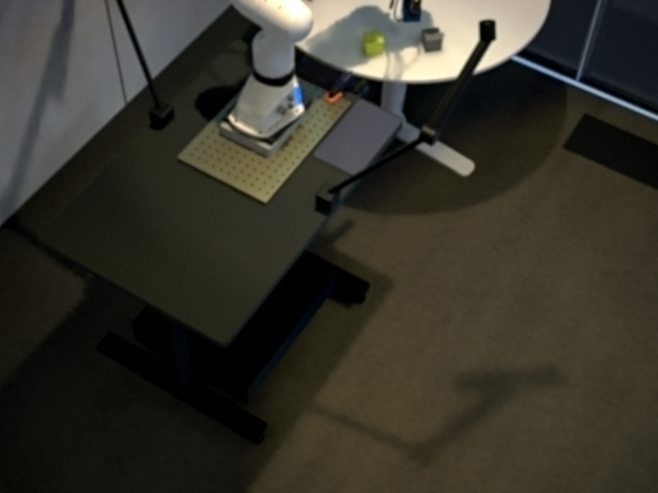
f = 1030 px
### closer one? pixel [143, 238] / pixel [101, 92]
Pretty sure it's pixel [143, 238].

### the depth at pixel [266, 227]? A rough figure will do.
About 9 ft.

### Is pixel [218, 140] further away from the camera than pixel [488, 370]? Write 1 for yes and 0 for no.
0

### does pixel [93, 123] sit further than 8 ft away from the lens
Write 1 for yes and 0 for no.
1

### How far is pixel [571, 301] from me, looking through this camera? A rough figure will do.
About 12 ft.

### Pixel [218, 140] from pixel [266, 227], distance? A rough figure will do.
Around 1 ft.

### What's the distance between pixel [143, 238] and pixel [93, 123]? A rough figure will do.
I'd say 4 ft.

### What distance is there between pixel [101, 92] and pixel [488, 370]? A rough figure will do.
Roughly 6 ft in a straight line.

